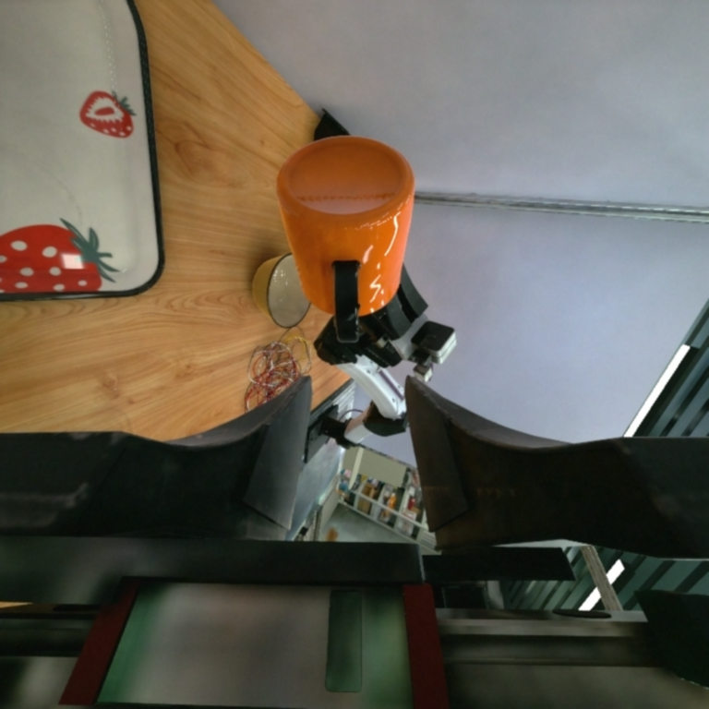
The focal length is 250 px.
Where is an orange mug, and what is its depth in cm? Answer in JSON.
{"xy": [347, 228], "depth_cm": 13.4}
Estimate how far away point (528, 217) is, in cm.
76.2
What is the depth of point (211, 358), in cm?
40.6
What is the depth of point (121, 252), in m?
0.26
